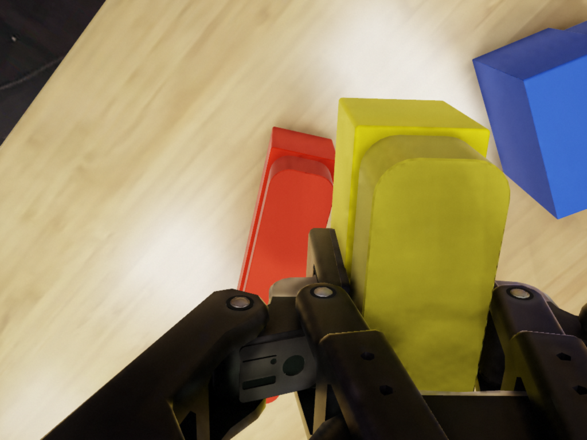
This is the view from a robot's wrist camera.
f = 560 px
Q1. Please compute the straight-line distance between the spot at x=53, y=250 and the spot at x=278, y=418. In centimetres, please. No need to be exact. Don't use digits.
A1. seventeen centimetres

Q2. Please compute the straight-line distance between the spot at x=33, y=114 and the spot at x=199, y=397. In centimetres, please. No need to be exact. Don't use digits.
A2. twenty-three centimetres

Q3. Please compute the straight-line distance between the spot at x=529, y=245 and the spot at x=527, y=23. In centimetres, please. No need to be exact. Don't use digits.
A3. twelve centimetres

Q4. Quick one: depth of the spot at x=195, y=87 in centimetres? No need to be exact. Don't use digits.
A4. twenty-seven centimetres

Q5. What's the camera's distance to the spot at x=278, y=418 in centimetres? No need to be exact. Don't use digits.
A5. thirty-six centimetres

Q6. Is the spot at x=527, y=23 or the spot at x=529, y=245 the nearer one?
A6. the spot at x=527, y=23

